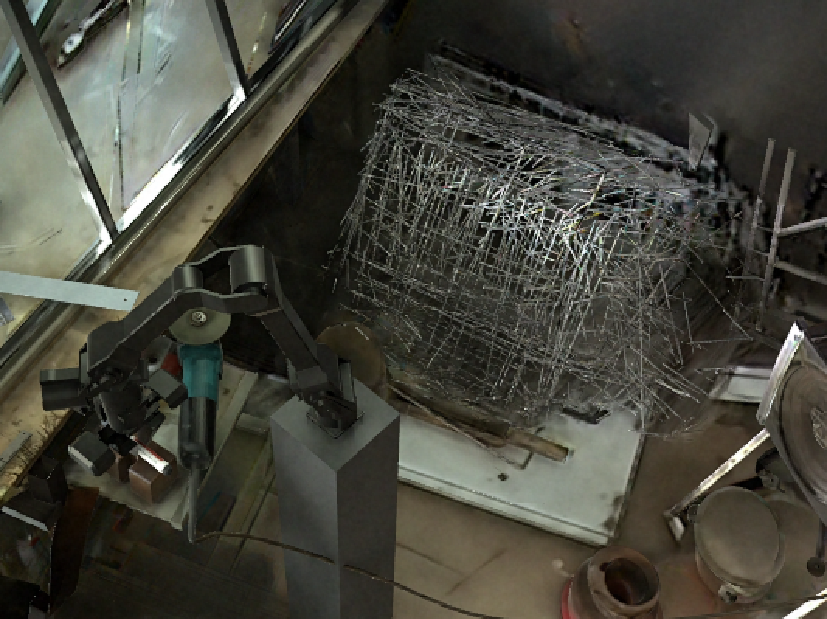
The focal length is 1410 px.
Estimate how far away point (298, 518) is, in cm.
233.8
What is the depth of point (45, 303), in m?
2.211
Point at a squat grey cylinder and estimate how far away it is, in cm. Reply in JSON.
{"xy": [730, 562], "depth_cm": 272.1}
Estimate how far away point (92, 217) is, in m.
2.256
